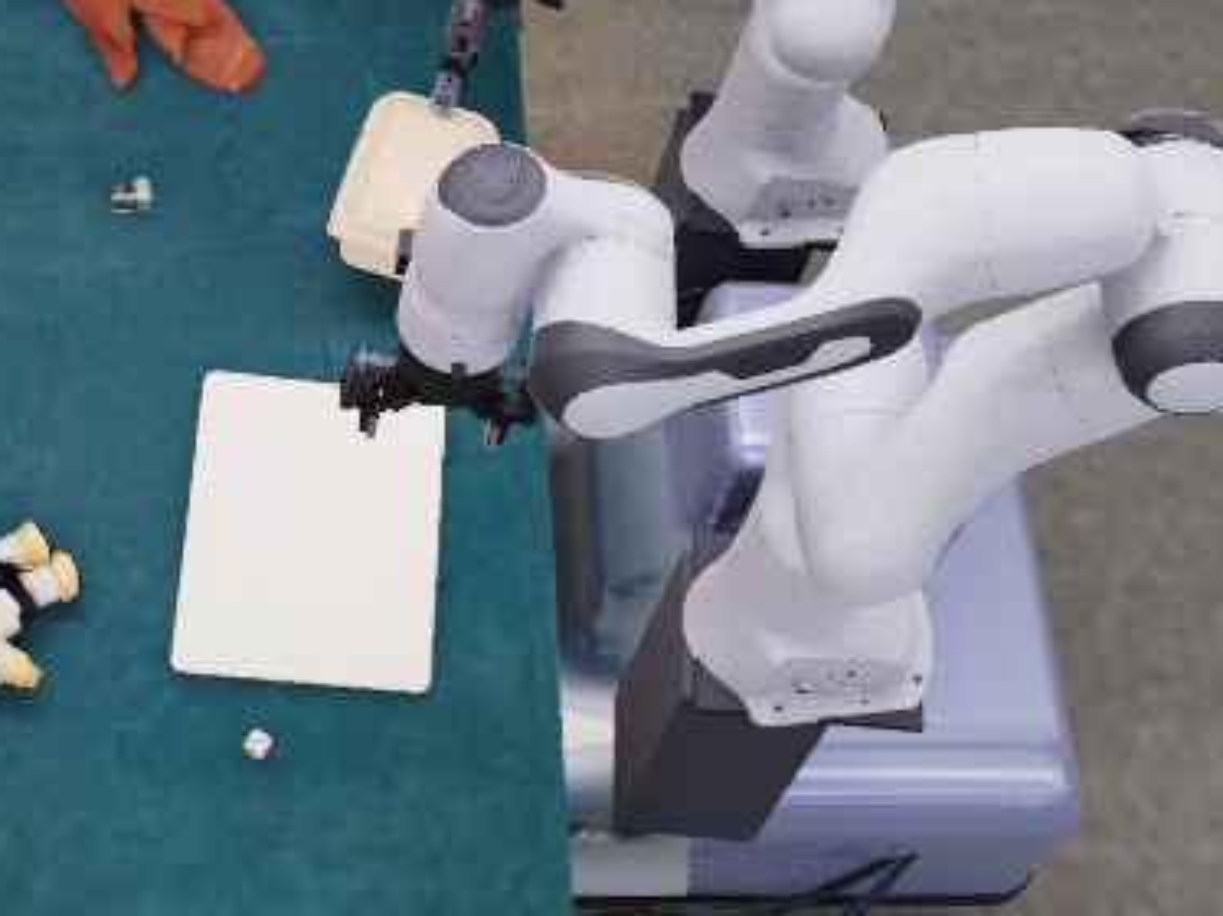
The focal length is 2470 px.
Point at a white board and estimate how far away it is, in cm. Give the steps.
Pixel: (269, 525)
Opposite edges: (186, 521), (437, 546)
Size in pixels = √((437 - 186)² + (546 - 521)²) = 252 px
True size ≈ 22.0 cm
Distance from the camera = focal length · true size / size in pixels = 2470 · 22.0 / 252 = 215.6 cm
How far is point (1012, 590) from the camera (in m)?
2.66
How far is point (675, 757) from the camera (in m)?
2.26
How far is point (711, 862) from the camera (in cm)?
253.8
